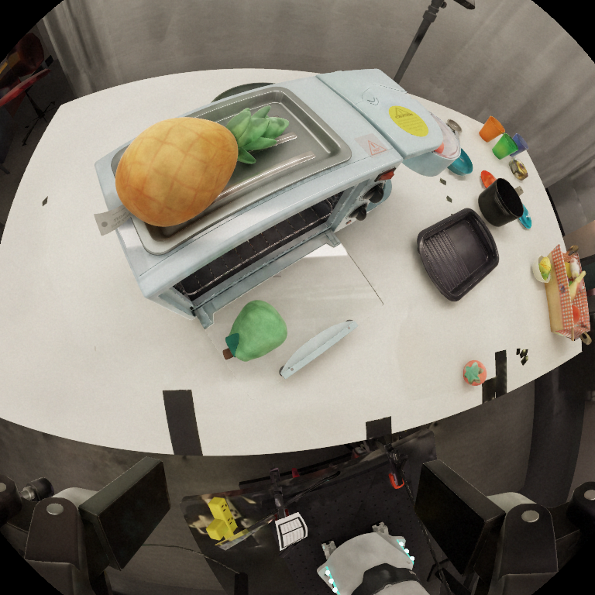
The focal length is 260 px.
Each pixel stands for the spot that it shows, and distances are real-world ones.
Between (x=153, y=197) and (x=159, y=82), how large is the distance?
681 mm

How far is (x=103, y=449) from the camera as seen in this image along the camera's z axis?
89.7cm

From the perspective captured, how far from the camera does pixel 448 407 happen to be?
1.390 ft

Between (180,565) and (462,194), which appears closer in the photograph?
(462,194)

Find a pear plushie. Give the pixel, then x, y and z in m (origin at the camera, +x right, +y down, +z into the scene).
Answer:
(253, 321), at (-0.051, 0.028, 0.301)

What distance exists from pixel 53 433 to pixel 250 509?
41.4 centimetres

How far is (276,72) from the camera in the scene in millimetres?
534

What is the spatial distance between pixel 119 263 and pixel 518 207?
91.8 centimetres

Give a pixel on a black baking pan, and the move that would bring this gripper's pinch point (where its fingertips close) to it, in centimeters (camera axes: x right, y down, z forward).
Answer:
(474, 256), offset (41.0, -16.2, 42.2)

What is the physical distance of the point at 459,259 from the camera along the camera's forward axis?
0.489 metres

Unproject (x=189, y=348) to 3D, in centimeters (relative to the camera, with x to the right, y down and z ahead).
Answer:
(-16.8, 7.9, 37.6)

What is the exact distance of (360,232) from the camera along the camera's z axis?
0.461 metres

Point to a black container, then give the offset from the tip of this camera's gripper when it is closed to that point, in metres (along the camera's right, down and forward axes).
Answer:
[502,195], offset (0.563, -0.346, 0.442)

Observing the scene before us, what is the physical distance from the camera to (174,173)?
14.5cm

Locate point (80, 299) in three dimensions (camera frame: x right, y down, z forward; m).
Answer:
(-0.390, 0.003, 0.355)

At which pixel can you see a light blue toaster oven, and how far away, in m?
(326, 290), 0.383 m

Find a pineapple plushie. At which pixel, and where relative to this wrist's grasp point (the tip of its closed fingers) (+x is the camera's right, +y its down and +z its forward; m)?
(175,186), offset (-0.080, -0.141, 0.072)

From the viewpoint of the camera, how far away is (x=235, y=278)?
0.360m

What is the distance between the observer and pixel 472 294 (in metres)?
0.482

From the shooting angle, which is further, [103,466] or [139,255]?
[103,466]

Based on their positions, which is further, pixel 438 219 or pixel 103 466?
pixel 103 466

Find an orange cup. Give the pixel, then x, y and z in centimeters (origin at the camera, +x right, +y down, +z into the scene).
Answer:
[494, 130], at (66.1, -55.9, 56.8)

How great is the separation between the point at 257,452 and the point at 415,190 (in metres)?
0.604
